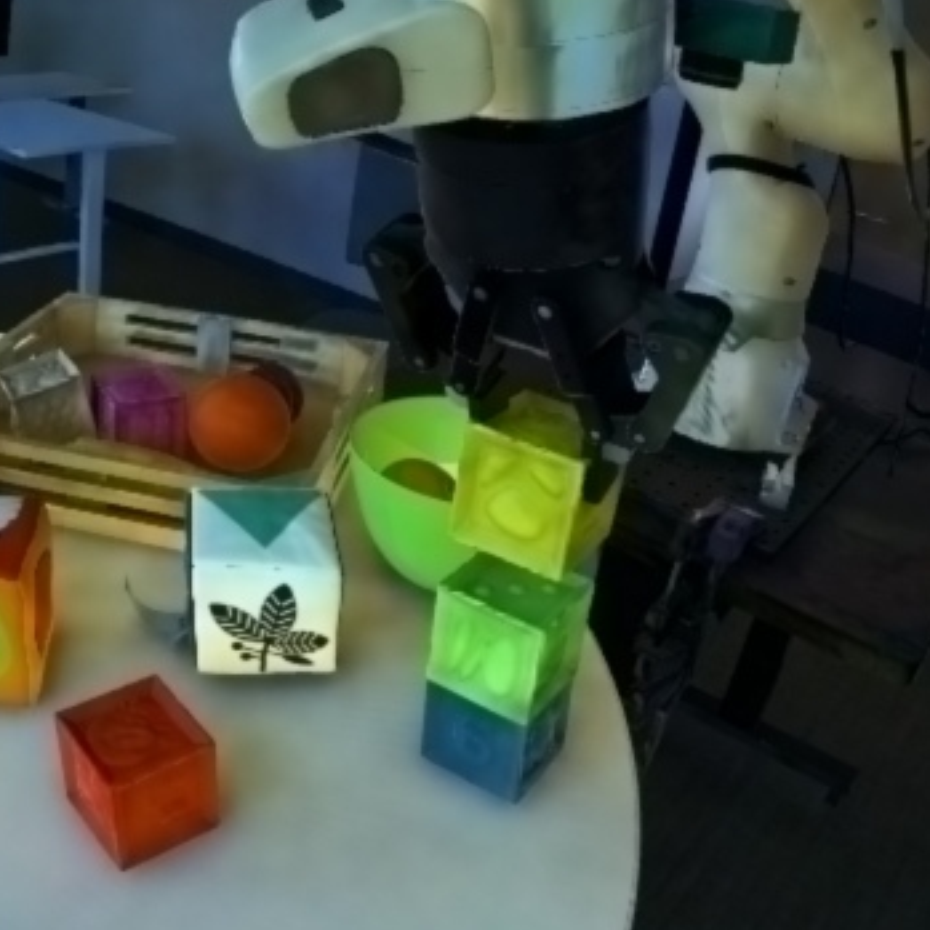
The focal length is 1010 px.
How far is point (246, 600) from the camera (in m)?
0.47
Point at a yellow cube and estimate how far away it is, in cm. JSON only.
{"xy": [510, 457], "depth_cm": 39.8}
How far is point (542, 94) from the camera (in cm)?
25.2
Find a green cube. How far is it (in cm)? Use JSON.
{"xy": [528, 635], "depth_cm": 42.7}
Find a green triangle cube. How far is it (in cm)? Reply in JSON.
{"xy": [267, 568], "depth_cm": 47.3}
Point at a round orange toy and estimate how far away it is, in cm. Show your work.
Pixel: (249, 430)
Edge pixels: (239, 373), (239, 470)
Apparent size = 470 - 373 = 97 px
Actual size ~ 6.7 cm
Distance from the camera = focal length * actual size / apparent size = 1010 * 6.7 / 97 = 69.8 cm
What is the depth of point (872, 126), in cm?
75.0
